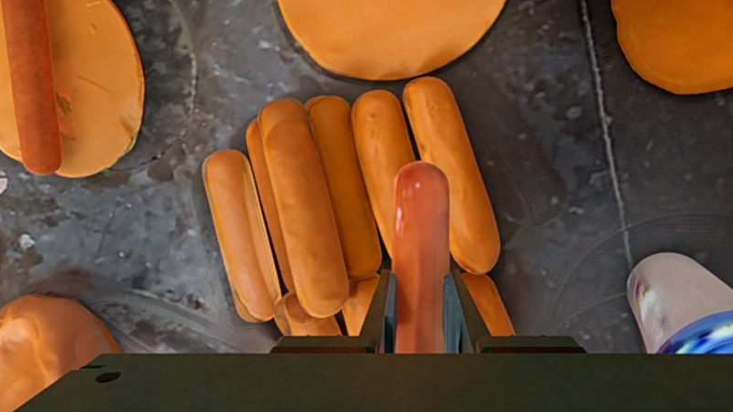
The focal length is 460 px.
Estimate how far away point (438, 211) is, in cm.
18.6
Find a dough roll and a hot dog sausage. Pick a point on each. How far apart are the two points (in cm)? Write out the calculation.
Dough roll: at (472, 200), depth: about 27.0 cm
Hot dog sausage: at (25, 46), depth: about 30.3 cm
Difference across the image: about 30.4 cm
Depth difference = 30.3 - 27.0 = 3.3 cm
Total distance = sqrt(difference across the image^2 + depth difference^2) = sqrt(30.4^2 + 3.3^2) = 30.6 cm
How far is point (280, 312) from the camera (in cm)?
30.4
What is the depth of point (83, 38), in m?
0.320
